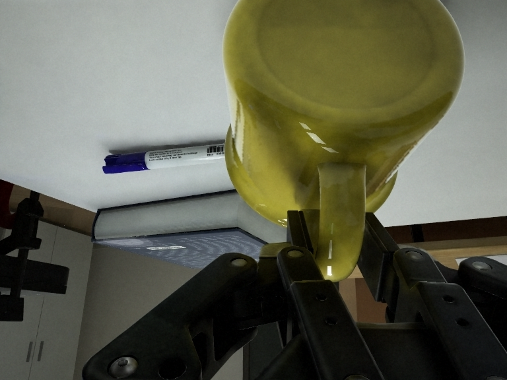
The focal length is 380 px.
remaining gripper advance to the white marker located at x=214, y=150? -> 5.5 inches.
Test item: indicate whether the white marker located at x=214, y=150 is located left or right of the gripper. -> Left.
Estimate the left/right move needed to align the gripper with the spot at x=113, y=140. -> Left by 5.9 inches.
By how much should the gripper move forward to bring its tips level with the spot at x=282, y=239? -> 12.7 inches.
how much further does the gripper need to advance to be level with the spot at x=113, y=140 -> 5.8 inches.
